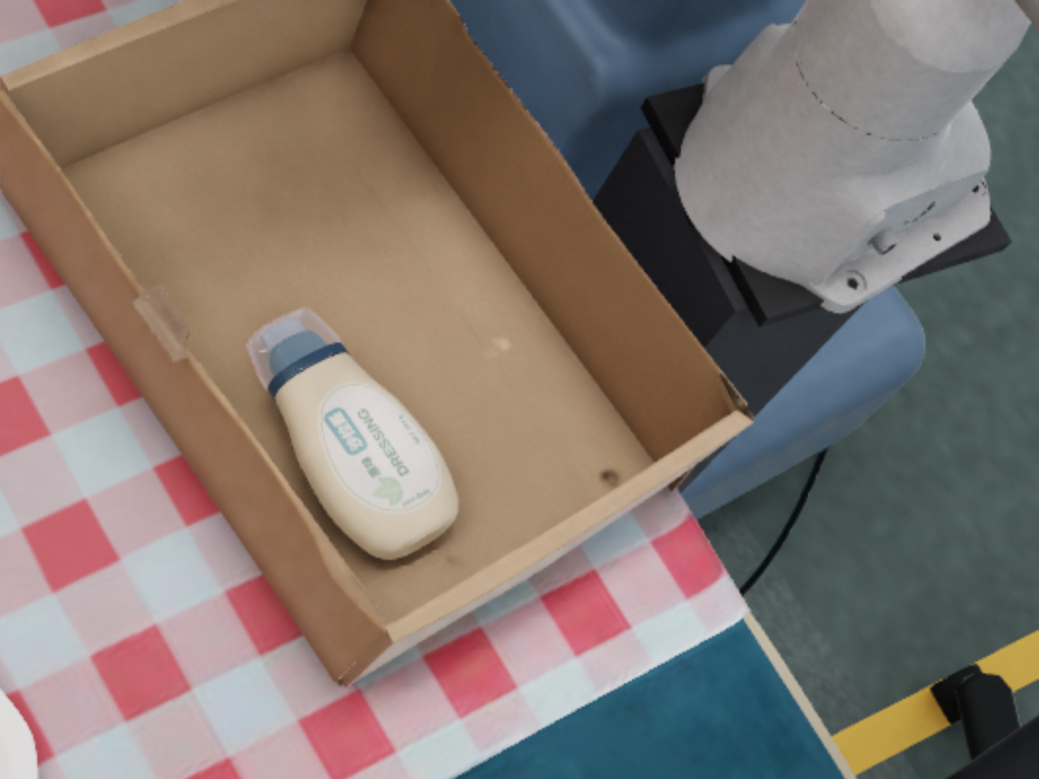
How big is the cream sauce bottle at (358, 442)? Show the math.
Real size ≈ 11.7 cm
Edges: (313, 366), (422, 547)
Size in pixels = √((422 − 313)² + (547 − 366)²) = 211 px
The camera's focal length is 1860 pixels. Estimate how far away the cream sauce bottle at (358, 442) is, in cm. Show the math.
Distance = focal length × real size ÷ size in pixels = 1860 × 11.7 ÷ 211 = 103.1 cm
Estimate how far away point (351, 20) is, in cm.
114.0
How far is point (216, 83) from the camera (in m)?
1.107
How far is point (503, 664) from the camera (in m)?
1.028
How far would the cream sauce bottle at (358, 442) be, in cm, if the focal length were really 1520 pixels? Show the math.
Distance = focal length × real size ÷ size in pixels = 1520 × 11.7 ÷ 211 = 84.3 cm
